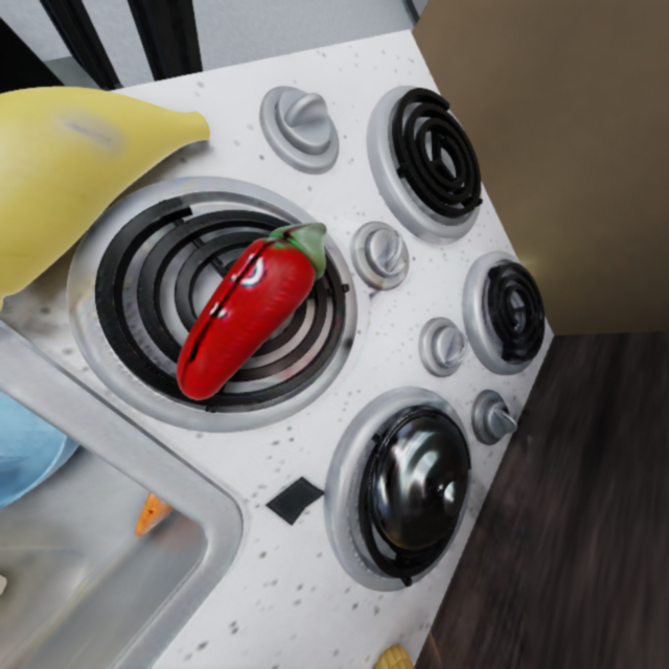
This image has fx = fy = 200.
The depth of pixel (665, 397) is 171 mm.
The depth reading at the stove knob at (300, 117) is 118 mm.
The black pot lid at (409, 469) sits 120 mm from the camera.
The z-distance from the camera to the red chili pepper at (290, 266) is 75 mm.
